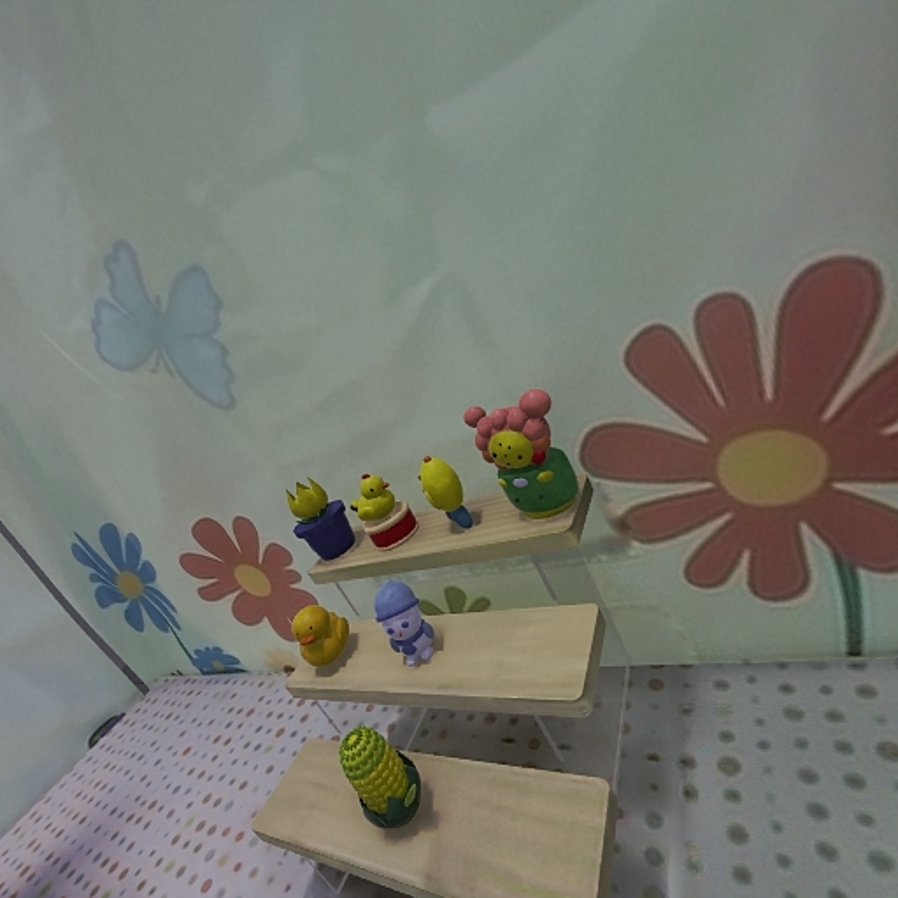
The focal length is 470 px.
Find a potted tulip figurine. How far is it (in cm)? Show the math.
Position in the image: (332, 542)
Endpoints: (296, 497), (350, 547)
Size in pixels = √((350 − 296)² + (547 − 497)²) = 74 px
True size ≈ 5.2 cm
Depth = focal length × true size / size in pixels = 470 × 5.2 / 74 = 33.0 cm
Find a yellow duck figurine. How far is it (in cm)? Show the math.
Position in the image: (330, 630)
Endpoints: (293, 624), (343, 649)
Size in pixels = √((343 − 293)² + (649 − 624)²) = 56 px
True size ≈ 3.4 cm
Depth = focal length × true size / size in pixels = 470 × 3.4 / 56 = 28.5 cm
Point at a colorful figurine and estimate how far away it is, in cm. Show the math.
Position in the image: (504, 441)
Endpoints: (506, 407), (543, 518)
Size in pixels = √((543 − 506)² + (518 − 407)²) = 117 px
True size ≈ 6.1 cm
Depth = focal length × true size / size in pixels = 470 × 6.1 / 117 = 24.5 cm
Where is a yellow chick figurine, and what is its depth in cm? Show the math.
Position in the image: (395, 528)
Endpoints: (361, 482), (404, 543)
Size in pixels = √((404 − 361)² + (543 − 482)²) = 75 px
True size ≈ 4.7 cm
Depth = focal length × true size / size in pixels = 470 × 4.7 / 75 = 29.5 cm
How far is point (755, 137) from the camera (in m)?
0.170
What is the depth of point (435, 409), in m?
0.289
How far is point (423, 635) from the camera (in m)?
0.254
